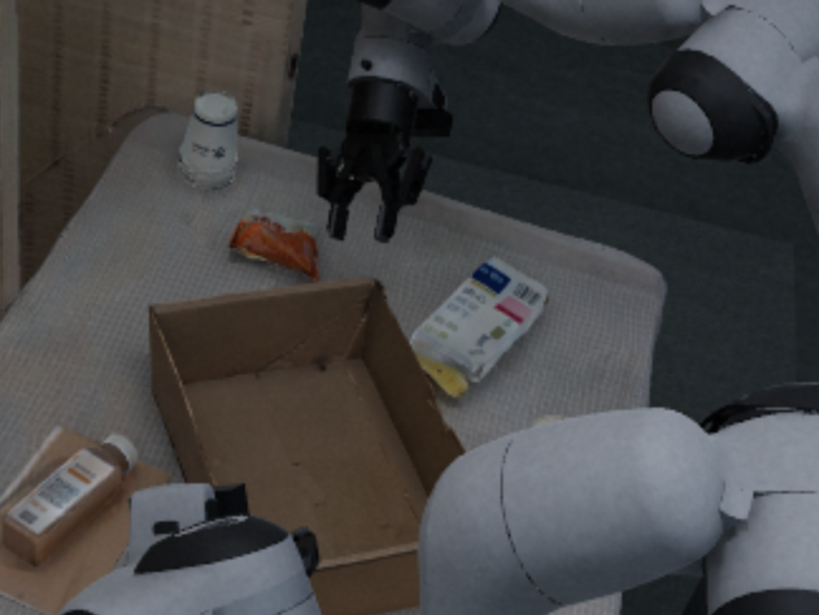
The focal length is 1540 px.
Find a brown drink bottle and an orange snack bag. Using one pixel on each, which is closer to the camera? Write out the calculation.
Brown drink bottle: pixel (44, 530), depth ~ 149.6 cm
Orange snack bag: pixel (297, 236), depth ~ 189.5 cm
Comparison: 149.6 < 189.5
Closer to the camera: brown drink bottle
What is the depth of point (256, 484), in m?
1.640
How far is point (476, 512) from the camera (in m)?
0.909
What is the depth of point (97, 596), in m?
1.049
